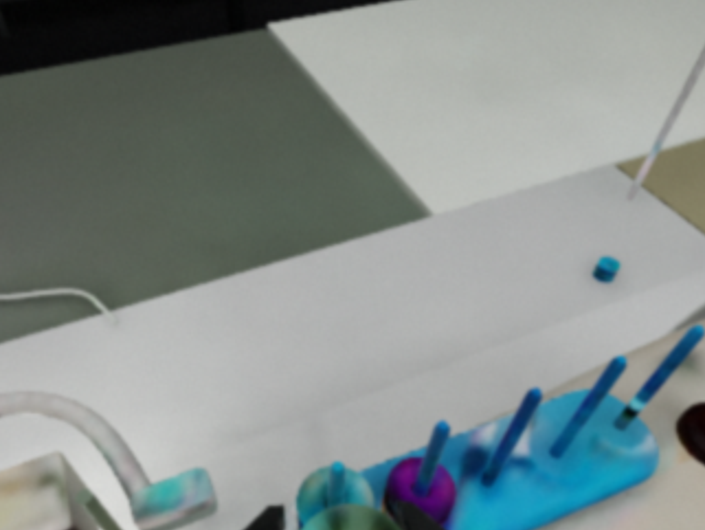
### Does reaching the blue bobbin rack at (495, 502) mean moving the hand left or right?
From the hand's current position, the blue bobbin rack at (495, 502) is to the right.

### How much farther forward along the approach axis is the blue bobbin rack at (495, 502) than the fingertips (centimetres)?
The forward offset of the blue bobbin rack at (495, 502) from the gripper's fingertips along the gripper's axis is 5.6 centimetres.

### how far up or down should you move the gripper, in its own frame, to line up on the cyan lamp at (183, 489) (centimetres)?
The up/down move of the end effector in its own frame that lines it up with the cyan lamp at (183, 489) is 7.2 centimetres down.

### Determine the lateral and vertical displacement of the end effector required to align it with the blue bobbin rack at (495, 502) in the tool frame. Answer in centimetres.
The alignment correction needed for the blue bobbin rack at (495, 502) in the gripper frame is 5.2 centimetres right and 5.7 centimetres down.

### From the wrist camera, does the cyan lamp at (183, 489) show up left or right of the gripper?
The lateral correction needed for the cyan lamp at (183, 489) is to the left.

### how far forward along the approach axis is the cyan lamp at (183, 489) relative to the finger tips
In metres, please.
The axial distance from the jaws to the cyan lamp at (183, 489) is 0.078 metres.

